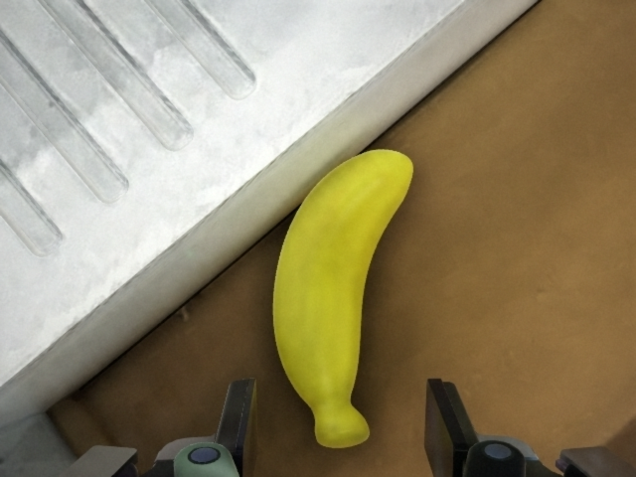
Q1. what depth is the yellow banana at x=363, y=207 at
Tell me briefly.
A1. The yellow banana at x=363, y=207 sits 22.2 centimetres from the camera.

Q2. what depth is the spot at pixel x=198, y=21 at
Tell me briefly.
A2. The spot at pixel x=198, y=21 sits 15.7 centimetres from the camera.

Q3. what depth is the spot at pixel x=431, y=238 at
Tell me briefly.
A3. The spot at pixel x=431, y=238 sits 24.6 centimetres from the camera.

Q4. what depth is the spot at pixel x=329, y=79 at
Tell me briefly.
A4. The spot at pixel x=329, y=79 sits 15.4 centimetres from the camera.

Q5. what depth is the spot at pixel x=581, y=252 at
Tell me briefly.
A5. The spot at pixel x=581, y=252 sits 23.9 centimetres from the camera.

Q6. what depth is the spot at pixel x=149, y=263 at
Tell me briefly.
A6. The spot at pixel x=149, y=263 sits 14.9 centimetres from the camera.

